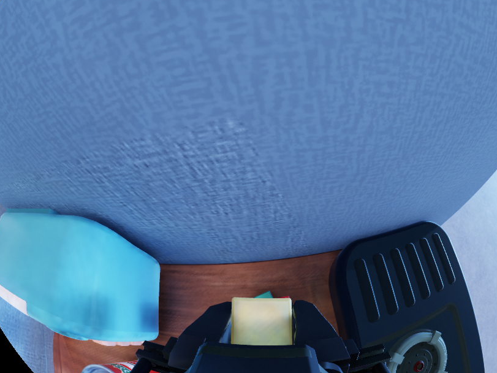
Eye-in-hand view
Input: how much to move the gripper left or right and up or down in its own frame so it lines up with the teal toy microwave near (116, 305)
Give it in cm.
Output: 11.6 centimetres left / 2.9 centimetres down
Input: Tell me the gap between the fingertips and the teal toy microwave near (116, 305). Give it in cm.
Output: about 12.1 centimetres
